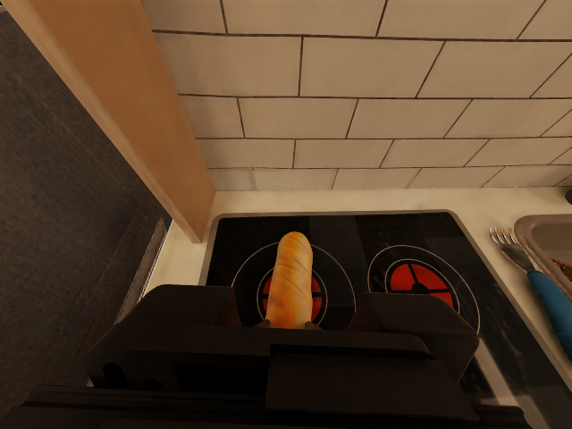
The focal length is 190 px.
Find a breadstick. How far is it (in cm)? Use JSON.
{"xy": [296, 289], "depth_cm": 13.8}
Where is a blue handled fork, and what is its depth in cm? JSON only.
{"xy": [559, 323], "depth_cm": 15.3}
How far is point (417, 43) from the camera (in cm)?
13.4
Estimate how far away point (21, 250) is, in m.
0.205
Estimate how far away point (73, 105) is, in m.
0.263
